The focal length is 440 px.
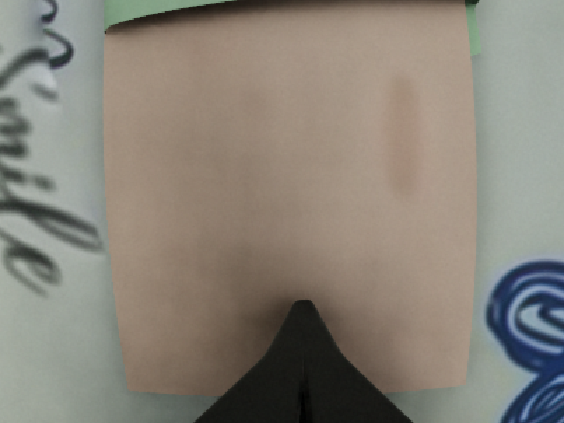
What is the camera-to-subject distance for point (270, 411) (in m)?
0.060

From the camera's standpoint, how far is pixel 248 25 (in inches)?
4.36

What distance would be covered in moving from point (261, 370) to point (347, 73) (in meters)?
0.077

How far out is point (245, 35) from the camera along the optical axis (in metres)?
0.111

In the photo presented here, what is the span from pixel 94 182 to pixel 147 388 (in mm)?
64

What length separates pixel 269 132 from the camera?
0.372ft

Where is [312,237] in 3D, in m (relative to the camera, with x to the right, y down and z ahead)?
(0.008, 0.007, 0.116)

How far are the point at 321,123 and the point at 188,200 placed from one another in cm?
4.1

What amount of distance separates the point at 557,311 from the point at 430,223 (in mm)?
55

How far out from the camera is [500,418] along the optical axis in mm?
121

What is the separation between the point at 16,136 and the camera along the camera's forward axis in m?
0.121

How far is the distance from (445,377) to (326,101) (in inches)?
3.43

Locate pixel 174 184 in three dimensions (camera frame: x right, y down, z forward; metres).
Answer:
(-0.029, -0.007, 0.116)

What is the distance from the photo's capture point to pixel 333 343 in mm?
85

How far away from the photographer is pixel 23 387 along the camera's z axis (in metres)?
0.128

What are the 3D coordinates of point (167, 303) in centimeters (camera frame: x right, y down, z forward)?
(-3.3, 2.6, 11.9)

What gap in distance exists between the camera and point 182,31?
0.366 ft

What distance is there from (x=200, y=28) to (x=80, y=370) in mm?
112
